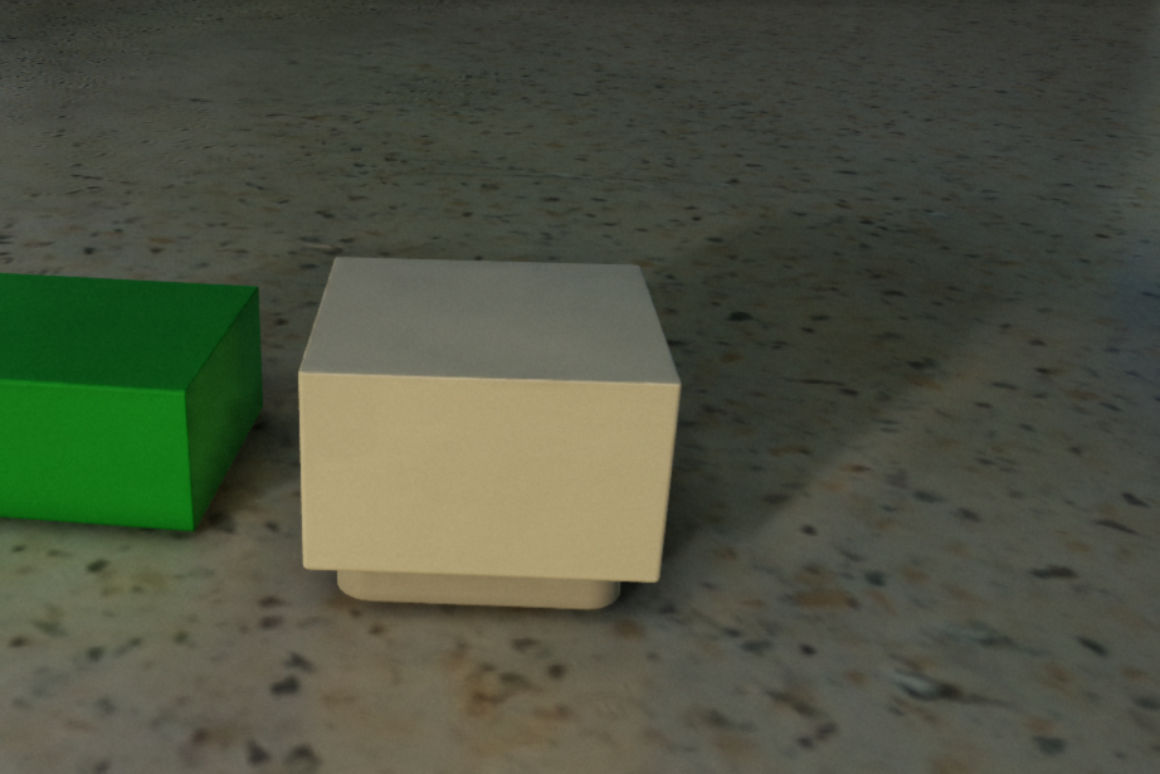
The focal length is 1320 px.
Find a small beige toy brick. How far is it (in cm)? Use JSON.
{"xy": [506, 457], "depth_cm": 11.2}
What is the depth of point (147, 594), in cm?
12.4
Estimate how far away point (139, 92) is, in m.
0.340
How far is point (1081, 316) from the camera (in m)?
0.195
